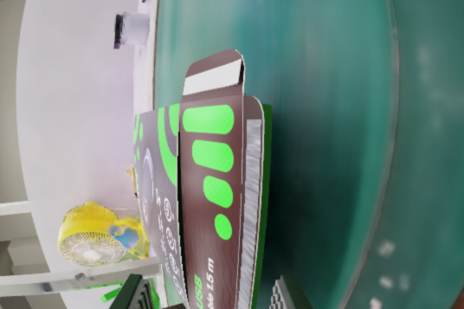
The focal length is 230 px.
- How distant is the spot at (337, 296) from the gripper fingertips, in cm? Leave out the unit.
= 8
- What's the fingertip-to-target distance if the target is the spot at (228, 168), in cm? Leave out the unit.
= 5
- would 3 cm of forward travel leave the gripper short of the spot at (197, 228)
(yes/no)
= Yes
